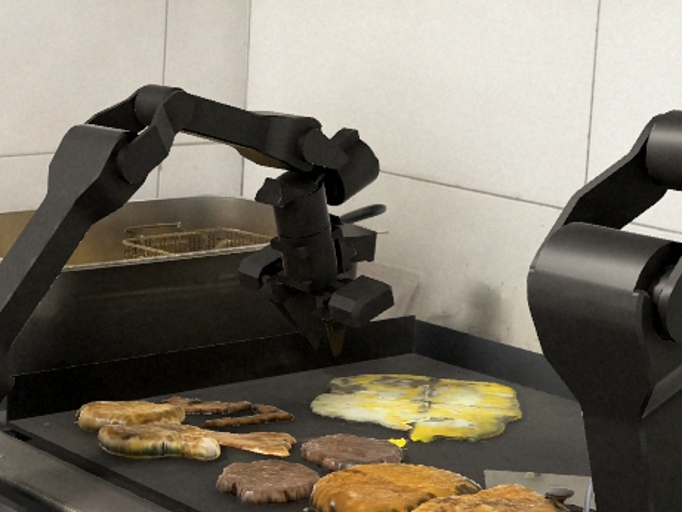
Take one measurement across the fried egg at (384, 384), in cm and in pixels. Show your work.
True size ≈ 11.0 cm
Opposite edges: (331, 380), (427, 389)
Apparent size = √((427 - 331)² + (389 - 380)²) = 96 px
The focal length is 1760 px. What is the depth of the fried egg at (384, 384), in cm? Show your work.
Depth = focal length × true size / apparent size = 1760 × 11.0 / 96 = 201.7 cm
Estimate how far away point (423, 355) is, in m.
2.157
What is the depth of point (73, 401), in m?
1.875
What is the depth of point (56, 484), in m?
1.672
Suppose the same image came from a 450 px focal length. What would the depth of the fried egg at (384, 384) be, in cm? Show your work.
Depth = focal length × true size / apparent size = 450 × 11.0 / 96 = 51.6 cm
